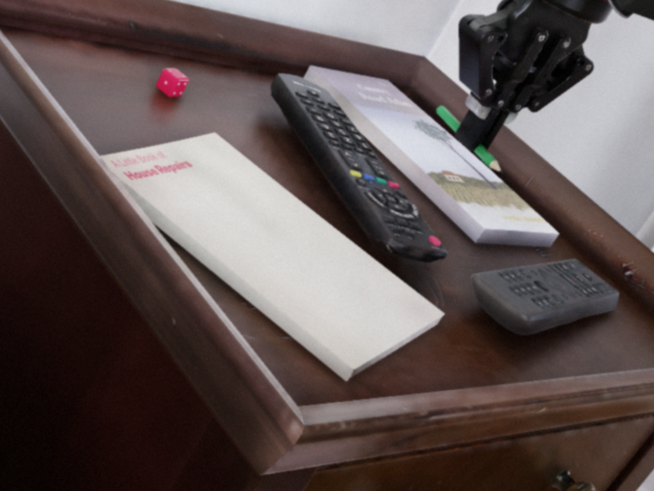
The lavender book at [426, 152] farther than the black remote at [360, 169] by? It's 132 mm deeper.
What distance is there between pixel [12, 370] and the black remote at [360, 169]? About 256 mm, straight-line.
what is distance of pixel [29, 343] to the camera Looks like 683 mm.
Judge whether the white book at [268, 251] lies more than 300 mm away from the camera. yes
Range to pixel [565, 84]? I'd say 896 mm.
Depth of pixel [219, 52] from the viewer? 886 mm, roughly.
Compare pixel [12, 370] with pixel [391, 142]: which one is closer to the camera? Pixel [12, 370] is closer.
